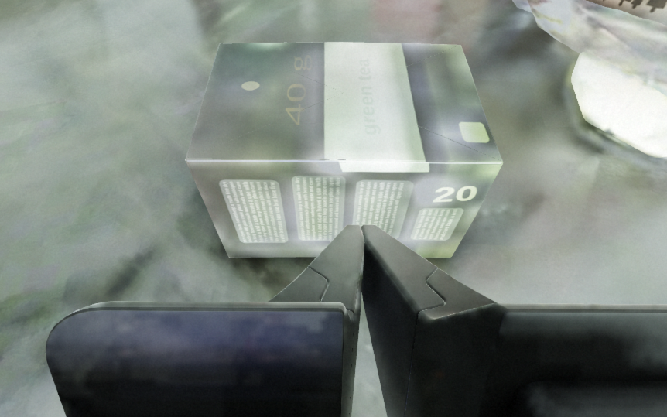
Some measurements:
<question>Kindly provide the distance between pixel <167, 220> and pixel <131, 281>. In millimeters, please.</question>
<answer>About 42 millimeters, straight-line.</answer>
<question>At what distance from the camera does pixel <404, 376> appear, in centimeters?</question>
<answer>Roughly 6.8 centimeters.</answer>
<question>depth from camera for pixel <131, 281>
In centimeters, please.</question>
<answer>Close to 21.6 centimeters.</answer>
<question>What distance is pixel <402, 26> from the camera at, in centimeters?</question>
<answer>Roughly 37.9 centimeters.</answer>
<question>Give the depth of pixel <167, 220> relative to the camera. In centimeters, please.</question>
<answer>24.0 centimeters, roughly.</answer>
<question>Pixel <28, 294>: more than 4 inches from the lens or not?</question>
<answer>Yep</answer>
